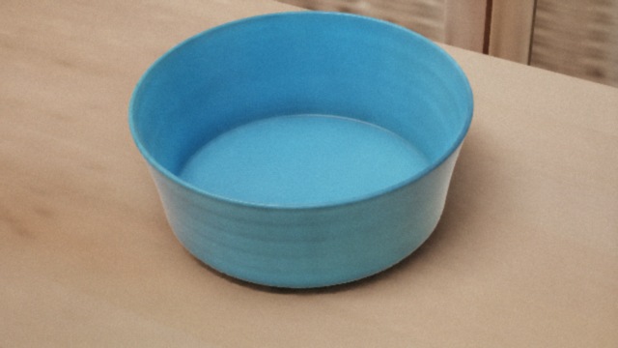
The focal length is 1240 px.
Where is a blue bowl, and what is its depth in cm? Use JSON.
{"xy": [251, 165], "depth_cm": 46.3}
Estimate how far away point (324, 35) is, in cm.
47.2
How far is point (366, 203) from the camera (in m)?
0.382
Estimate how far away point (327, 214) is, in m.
0.382
